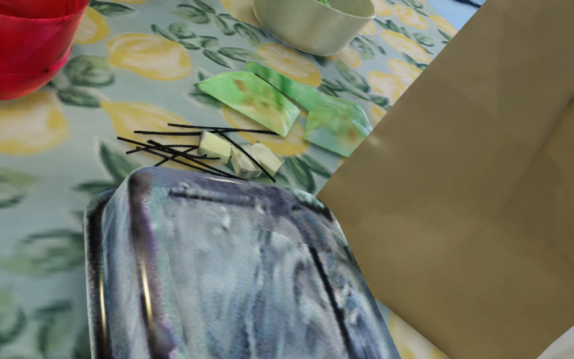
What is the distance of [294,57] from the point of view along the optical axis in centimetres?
68.7

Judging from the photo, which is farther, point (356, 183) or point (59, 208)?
point (356, 183)

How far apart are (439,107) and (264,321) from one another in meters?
0.16

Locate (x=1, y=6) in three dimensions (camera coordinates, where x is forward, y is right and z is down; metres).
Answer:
(0.468, -0.209, -0.127)

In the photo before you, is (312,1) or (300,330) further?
(312,1)

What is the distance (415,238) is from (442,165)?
2.24 inches

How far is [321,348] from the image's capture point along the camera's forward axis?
0.973ft

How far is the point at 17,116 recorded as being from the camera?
0.41m

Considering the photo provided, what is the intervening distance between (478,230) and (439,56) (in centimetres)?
12.3

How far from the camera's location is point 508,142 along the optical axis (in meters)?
0.37

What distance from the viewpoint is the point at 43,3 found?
0.47m

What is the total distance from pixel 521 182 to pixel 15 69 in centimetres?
31.7

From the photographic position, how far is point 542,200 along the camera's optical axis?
1.221 ft

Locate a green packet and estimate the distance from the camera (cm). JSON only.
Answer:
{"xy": [334, 129], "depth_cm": 57.8}

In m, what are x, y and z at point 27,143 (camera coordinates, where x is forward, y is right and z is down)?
(0.400, -0.163, -0.023)

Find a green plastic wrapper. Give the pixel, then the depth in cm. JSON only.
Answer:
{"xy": [239, 96], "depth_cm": 54.4}

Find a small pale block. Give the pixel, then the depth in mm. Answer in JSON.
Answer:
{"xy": [244, 168], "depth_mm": 474}

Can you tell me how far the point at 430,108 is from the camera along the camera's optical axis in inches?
14.57

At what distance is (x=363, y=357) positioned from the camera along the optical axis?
0.30 metres

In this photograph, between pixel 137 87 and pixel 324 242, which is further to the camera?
pixel 137 87
